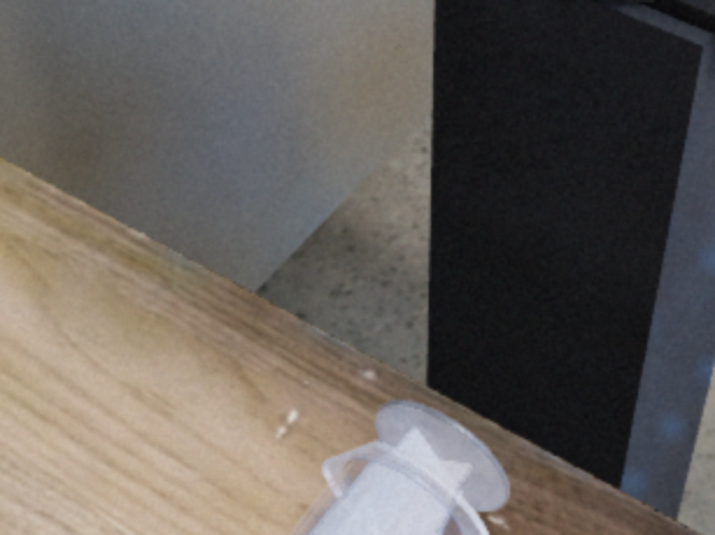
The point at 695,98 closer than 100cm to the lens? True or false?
true

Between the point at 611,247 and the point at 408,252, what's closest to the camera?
the point at 611,247

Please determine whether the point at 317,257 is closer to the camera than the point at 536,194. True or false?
false

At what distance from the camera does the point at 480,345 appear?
100cm

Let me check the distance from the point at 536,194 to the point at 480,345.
15cm

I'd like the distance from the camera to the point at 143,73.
142cm

